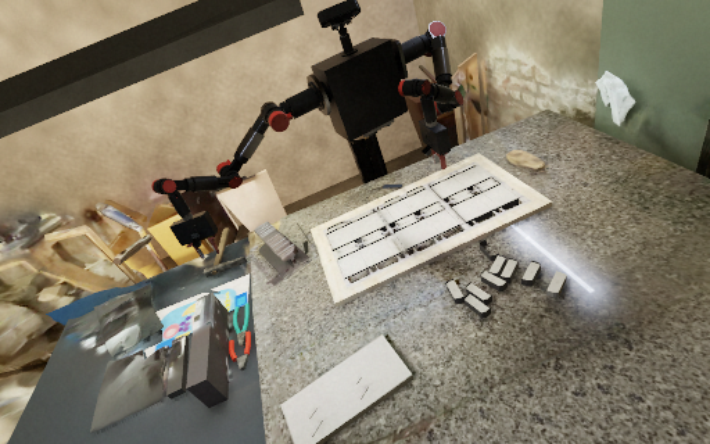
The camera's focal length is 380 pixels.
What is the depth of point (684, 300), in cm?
80.6
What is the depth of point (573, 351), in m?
0.797
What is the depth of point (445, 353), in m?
0.885
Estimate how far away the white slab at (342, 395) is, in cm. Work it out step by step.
Actual size ≈ 29.4 cm
Endpoints: (290, 432), (398, 356)
Apparent size = √((398 - 290)² + (432 - 356)²) = 132 px
Depth = focal length · actual size / apparent size = 380 · 29.4 / 132 = 84.6 cm
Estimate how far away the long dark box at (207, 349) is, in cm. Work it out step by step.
Actual size ≈ 33.3 cm
Endpoints: (207, 294), (207, 406)
Apparent size = 406 - 294 = 112 px
Depth = focal length · actual size / apparent size = 380 · 33.3 / 112 = 113.0 cm
